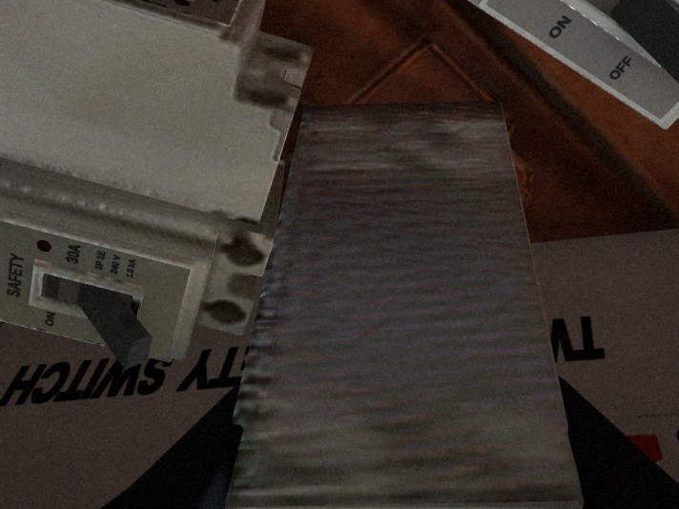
### Describe the move, relative to the hand, that would put the fingertips at the white breaker at column 182, row 111. Say it as you would aloud.
Left forty-seven millimetres, up six millimetres, forward eighty-six millimetres

